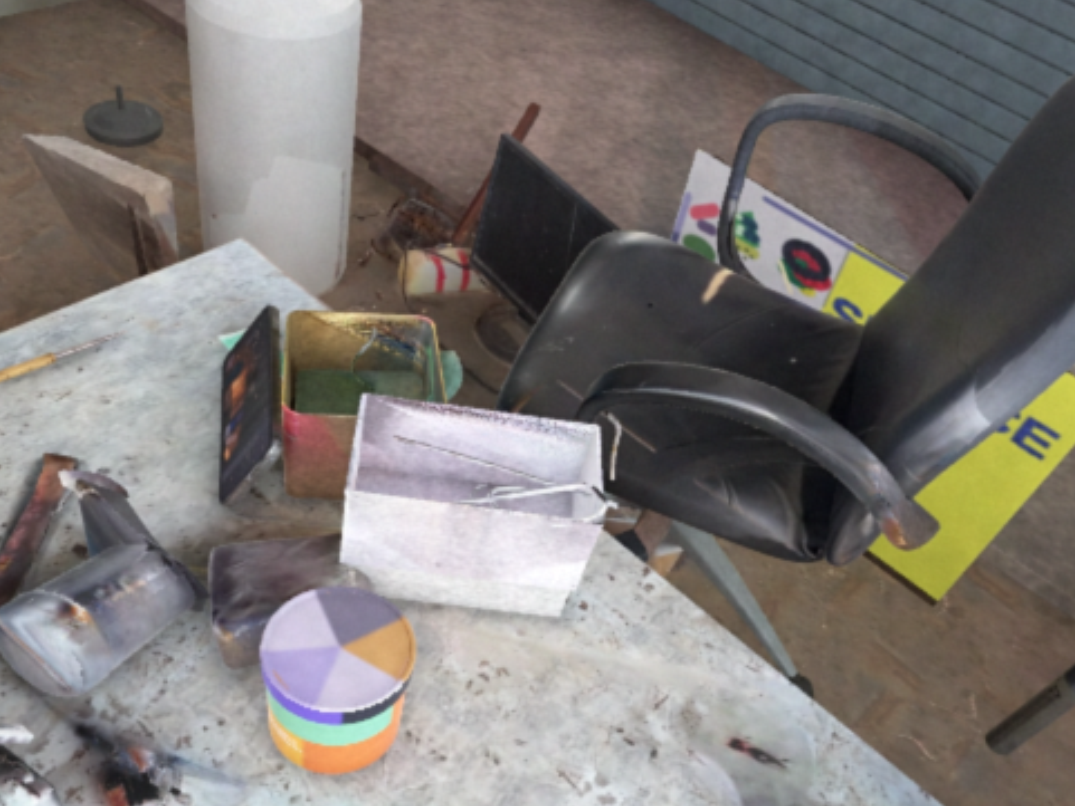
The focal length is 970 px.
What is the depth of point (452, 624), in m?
0.735
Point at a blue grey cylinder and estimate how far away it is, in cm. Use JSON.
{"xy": [101, 590], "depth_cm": 61.7}
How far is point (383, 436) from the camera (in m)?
0.736
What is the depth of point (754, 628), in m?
1.712
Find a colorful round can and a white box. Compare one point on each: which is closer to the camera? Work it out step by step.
Colorful round can: at (293, 742), depth ≈ 62.2 cm
White box: at (432, 487), depth ≈ 76.0 cm
Compare the depths: 62.2 < 76.0
Closer to the camera: colorful round can
